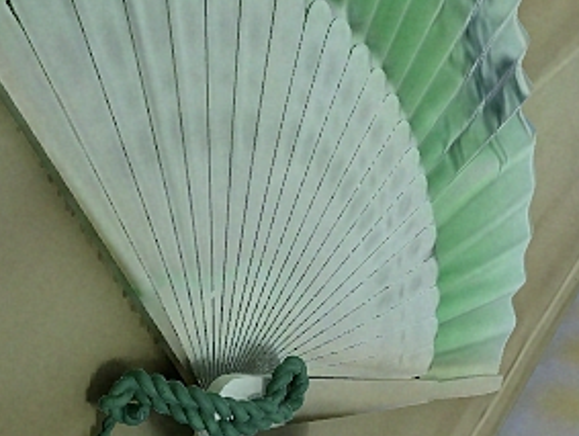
Checking: how far is pixel <164, 7> from the green folding fan at <224, 156>? (Unit: cm)
Answer:
2.9
Quick check: how far is pixel <123, 242> from pixel <336, 412>? (Unit: cm)
Answer:
6.5
What is the depth value of pixel <164, 7>? (Unit: cm)
Answer:
10.9
Determine whether the green folding fan at <224, 156> is positioned at a distance of less than 17 cm from the camera. (yes/no)
Answer:
Yes
Quick one: depth of pixel <129, 332>? (Unit: cm)
Answer:
11.8
Need the farther of pixel <123, 242> and pixel <530, 377> from the camera.
Answer:
pixel <530, 377>
Is pixel <336, 412> more distant from the camera than 20 cm? (yes/no)
Answer:
No
Need the closer of pixel <35, 82> and pixel <244, 166> to the camera.
Answer:
pixel <35, 82>
